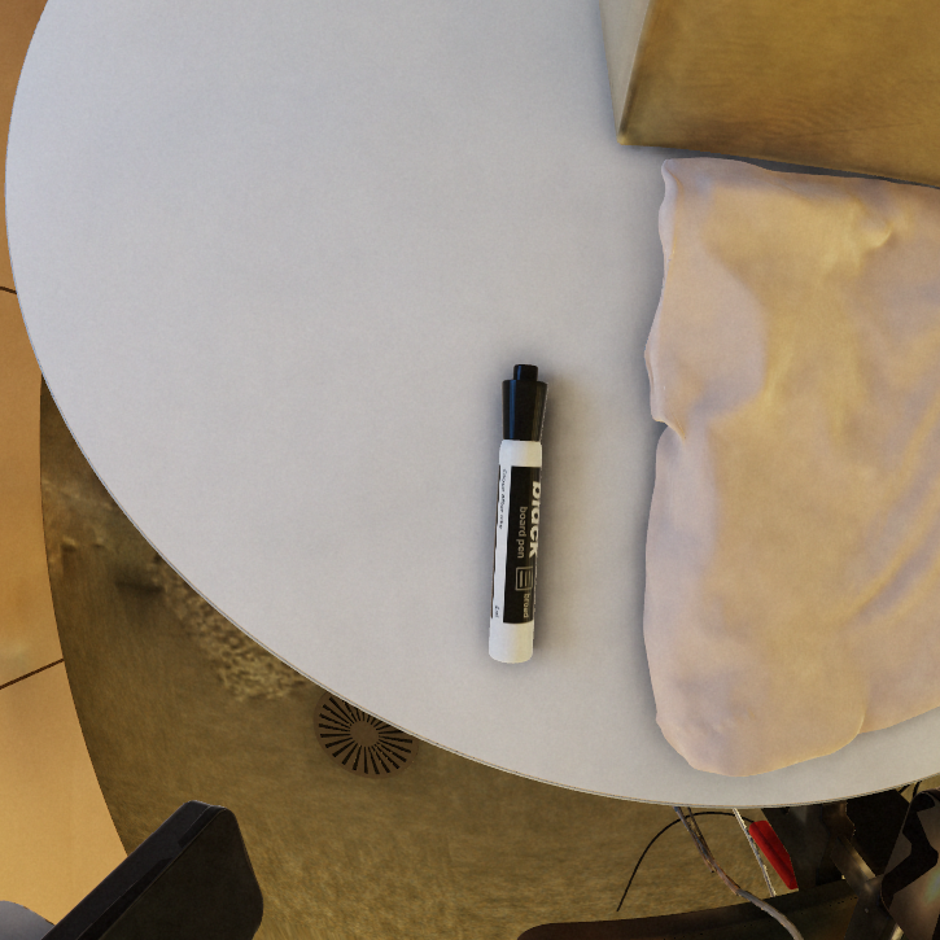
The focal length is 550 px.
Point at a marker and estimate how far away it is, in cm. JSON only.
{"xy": [516, 458], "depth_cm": 21.4}
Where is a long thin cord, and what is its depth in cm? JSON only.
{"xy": [753, 899], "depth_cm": 21.9}
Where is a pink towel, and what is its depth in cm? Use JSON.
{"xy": [874, 512], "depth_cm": 23.2}
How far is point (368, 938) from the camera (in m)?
0.95
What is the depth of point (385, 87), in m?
0.23
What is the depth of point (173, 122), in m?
0.23
